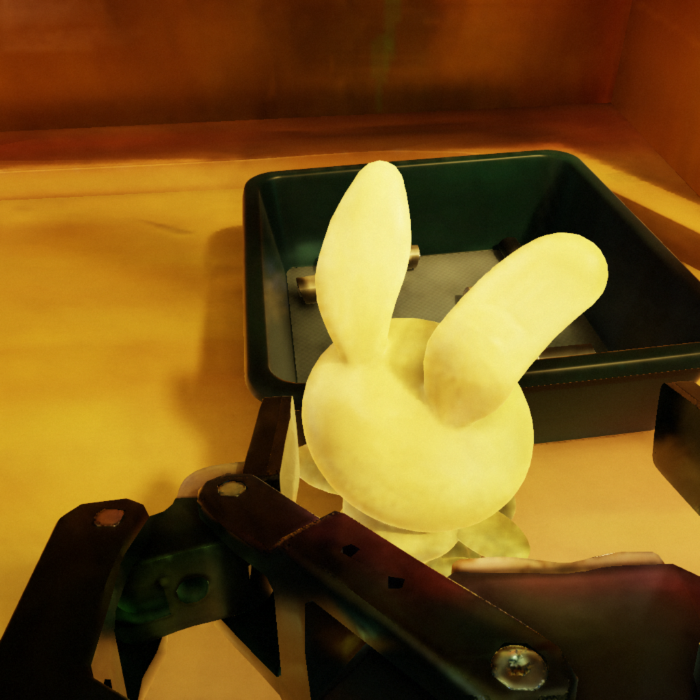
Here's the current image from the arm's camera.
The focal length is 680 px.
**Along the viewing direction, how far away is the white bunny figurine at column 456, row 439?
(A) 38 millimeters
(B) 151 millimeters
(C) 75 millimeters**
(B)

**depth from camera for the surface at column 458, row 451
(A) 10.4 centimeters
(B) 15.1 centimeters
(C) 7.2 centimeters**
(B)

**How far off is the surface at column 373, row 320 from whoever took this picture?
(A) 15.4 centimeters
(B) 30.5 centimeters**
(A)

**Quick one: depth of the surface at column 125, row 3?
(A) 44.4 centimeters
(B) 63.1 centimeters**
(A)

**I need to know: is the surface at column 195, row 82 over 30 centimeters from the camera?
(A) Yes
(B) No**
(A)

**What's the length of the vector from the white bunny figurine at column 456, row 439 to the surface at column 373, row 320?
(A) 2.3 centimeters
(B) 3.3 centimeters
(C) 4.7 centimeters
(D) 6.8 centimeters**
(B)

